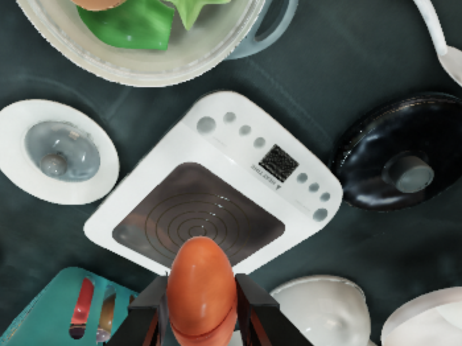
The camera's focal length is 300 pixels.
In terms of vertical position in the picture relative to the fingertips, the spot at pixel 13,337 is further down.
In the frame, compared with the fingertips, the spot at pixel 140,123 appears higher.
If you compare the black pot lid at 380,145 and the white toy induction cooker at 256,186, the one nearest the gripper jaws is the white toy induction cooker.
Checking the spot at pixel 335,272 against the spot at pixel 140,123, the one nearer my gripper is the spot at pixel 140,123.
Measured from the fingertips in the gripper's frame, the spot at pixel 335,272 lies 0.155 m to the right, 0.120 m down and 0.160 m forward.
